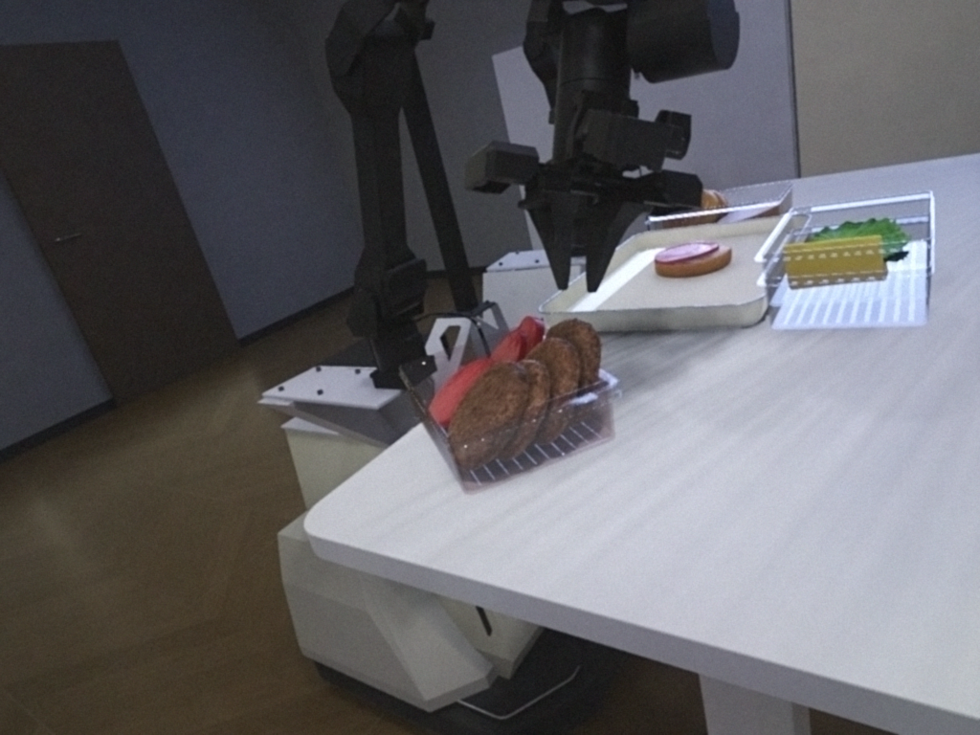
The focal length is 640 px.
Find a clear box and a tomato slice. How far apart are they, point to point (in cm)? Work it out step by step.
Clear box: at (519, 451), depth ≈ 46.0 cm
Tomato slice: at (679, 254), depth ≈ 83.1 cm
Offset across the image ≈ 30.9 cm
Depth offset = 83.1 − 46.0 = 37.1 cm
Straight-line distance = √(offset across the image² + depth offset²) = √(30.9² + 37.1²) = 48.3 cm
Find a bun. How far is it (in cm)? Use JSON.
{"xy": [711, 259], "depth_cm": 80.3}
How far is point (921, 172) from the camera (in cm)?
107.0
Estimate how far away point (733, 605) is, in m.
0.313
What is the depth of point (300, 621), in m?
1.321
